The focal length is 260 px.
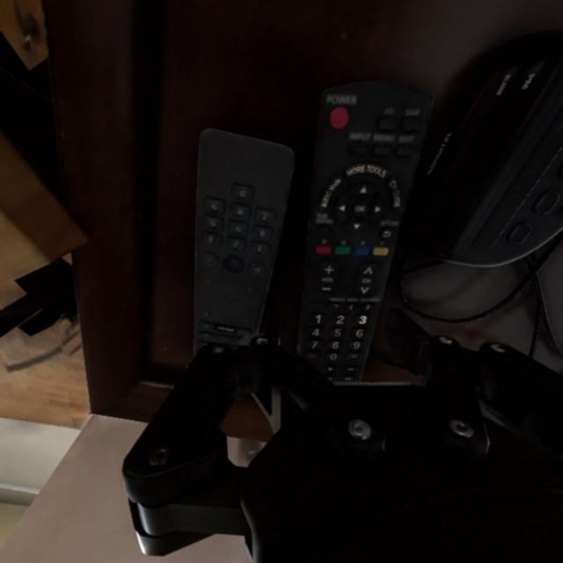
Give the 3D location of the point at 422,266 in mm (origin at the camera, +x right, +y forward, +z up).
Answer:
(90, 167, 10)

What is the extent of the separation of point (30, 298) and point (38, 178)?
0.119 m

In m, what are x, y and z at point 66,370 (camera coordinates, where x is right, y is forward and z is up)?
(-0.950, 1.156, -0.394)

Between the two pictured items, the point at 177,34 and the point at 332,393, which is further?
the point at 177,34

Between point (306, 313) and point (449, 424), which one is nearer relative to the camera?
point (449, 424)

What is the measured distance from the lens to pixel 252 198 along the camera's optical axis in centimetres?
13.2

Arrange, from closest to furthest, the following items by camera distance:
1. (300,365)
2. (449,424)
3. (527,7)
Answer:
(449,424) < (300,365) < (527,7)

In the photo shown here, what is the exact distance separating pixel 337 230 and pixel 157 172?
108 mm

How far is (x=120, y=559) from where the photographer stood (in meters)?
0.839

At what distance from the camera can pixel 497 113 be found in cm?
11.4

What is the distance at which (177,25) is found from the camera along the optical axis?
12.0cm

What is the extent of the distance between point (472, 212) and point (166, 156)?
158 mm

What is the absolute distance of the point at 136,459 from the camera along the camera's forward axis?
62 mm

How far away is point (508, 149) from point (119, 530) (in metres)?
1.361

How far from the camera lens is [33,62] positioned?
644 mm

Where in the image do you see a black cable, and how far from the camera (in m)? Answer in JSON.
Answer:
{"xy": [537, 263], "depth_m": 0.161}

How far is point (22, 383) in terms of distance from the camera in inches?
47.14

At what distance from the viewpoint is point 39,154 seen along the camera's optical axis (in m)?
0.136

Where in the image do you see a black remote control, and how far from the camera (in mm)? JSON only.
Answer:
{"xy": [361, 205], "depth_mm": 133}
